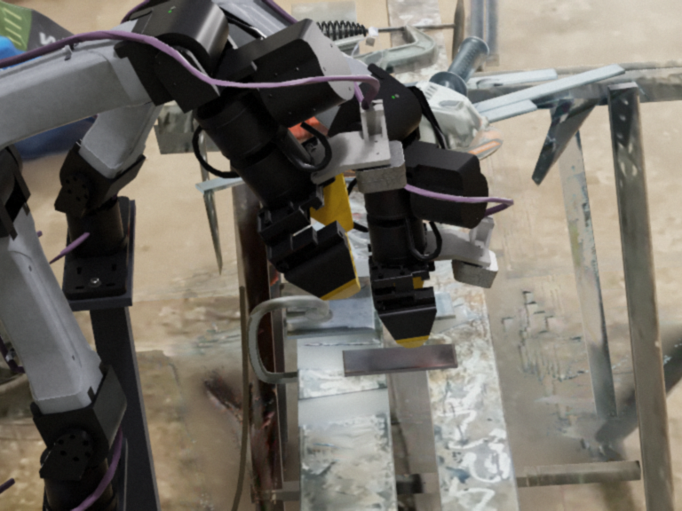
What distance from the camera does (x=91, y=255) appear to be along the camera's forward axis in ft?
7.16

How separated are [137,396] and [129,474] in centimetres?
12.6

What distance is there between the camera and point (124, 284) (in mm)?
2134

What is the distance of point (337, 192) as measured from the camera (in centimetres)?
165.7

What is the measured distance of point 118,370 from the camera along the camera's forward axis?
7.510 ft

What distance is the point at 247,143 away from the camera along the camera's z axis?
1.53m

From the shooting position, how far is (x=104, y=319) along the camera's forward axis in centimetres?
224.6

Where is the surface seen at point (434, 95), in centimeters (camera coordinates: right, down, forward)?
(11.6, -19.8, 231.6)

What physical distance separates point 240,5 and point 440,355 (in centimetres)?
44.2

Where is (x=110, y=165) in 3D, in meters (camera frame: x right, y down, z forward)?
(-0.255, -0.100, 2.082)

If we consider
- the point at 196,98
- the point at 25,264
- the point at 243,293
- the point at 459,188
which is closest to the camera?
the point at 196,98

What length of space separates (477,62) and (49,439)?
0.91m

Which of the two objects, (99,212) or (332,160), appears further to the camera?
(99,212)

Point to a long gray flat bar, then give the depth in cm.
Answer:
(517, 77), 252.2 cm

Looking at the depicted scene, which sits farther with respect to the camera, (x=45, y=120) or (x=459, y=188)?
(x=459, y=188)

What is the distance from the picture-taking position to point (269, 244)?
1.57 m

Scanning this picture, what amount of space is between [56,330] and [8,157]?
0.16 metres

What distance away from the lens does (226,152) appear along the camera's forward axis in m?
1.55
